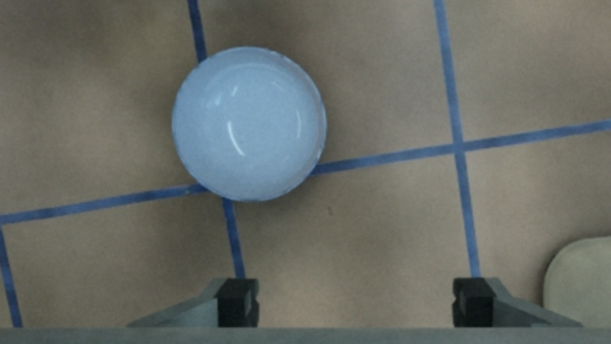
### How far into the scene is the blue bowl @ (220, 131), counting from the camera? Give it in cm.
41.6

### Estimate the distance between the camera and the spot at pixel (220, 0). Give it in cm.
40.9

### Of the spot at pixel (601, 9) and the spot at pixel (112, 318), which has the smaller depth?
spot at pixel (601, 9)

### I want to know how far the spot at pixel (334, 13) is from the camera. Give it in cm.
39.5

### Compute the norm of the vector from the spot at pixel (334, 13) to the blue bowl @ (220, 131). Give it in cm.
16.1

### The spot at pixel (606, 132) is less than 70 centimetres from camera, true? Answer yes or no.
yes

